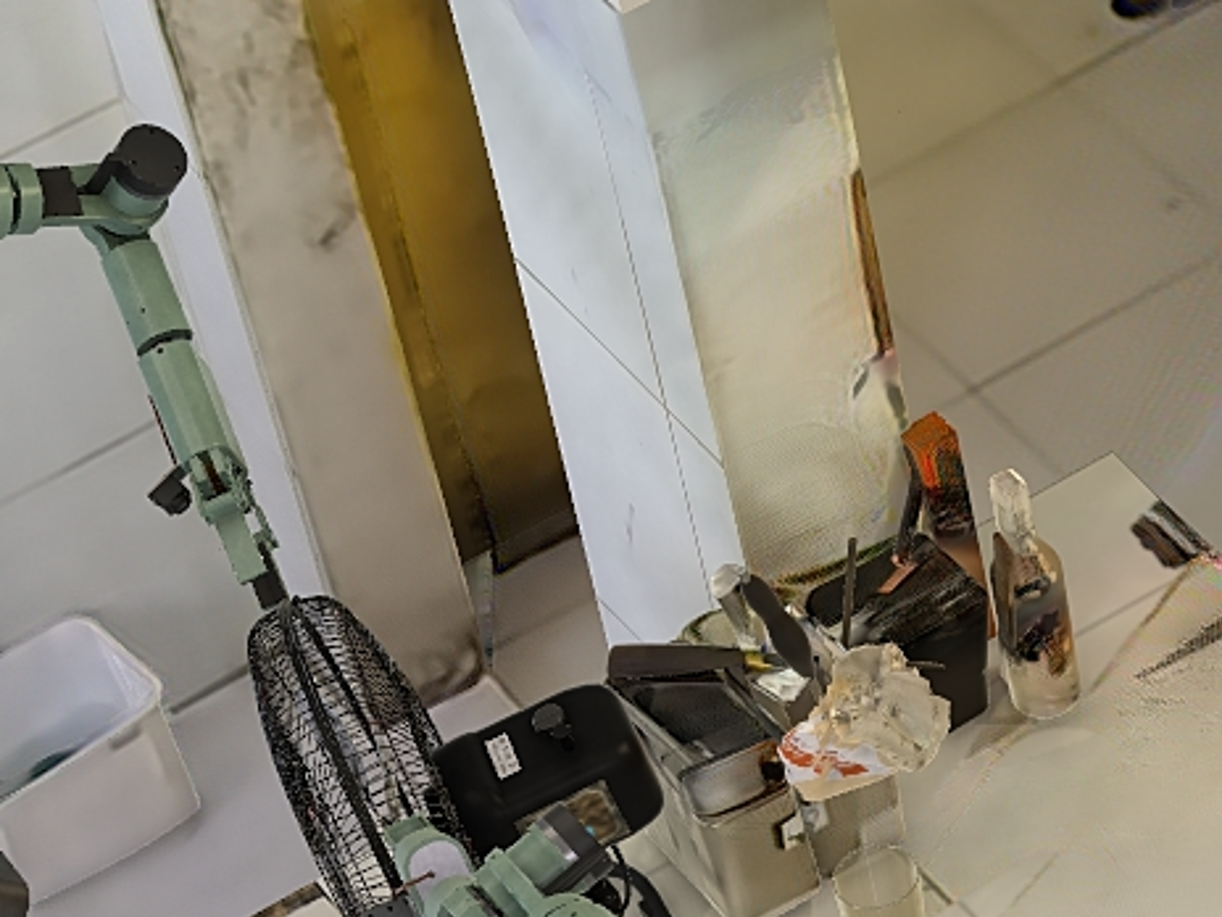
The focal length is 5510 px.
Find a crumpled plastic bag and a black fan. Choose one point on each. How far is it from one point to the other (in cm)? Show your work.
Crumpled plastic bag: at (878, 739), depth ≈ 427.6 cm
Black fan: at (499, 760), depth ≈ 413.7 cm
Gap across the image ≈ 28.2 cm
Depth gap = 427.6 - 413.7 = 13.9 cm
Straight-line distance = √(gap across the image² + depth gap²) = √(28.2² + 13.9²) = 31.4 cm
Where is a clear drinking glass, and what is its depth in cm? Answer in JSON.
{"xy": [891, 878], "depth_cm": 434.9}
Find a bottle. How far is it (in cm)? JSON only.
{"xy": [1046, 615], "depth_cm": 448.4}
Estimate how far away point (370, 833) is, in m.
3.96
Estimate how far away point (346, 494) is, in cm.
571.2
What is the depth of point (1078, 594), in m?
4.67
